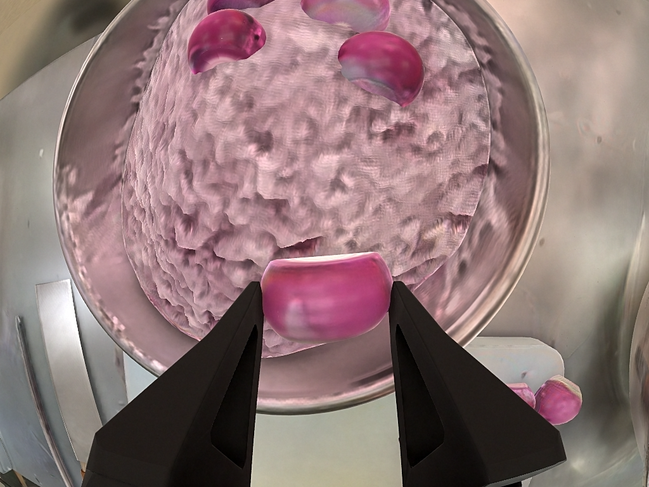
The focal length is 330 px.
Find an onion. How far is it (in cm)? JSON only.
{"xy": [328, 286], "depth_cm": 10.3}
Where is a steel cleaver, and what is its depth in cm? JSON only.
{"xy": [78, 389], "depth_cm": 29.0}
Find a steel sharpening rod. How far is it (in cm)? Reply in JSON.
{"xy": [26, 366], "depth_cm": 30.4}
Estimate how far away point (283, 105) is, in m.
0.137
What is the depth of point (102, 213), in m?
0.207
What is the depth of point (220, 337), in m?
0.079
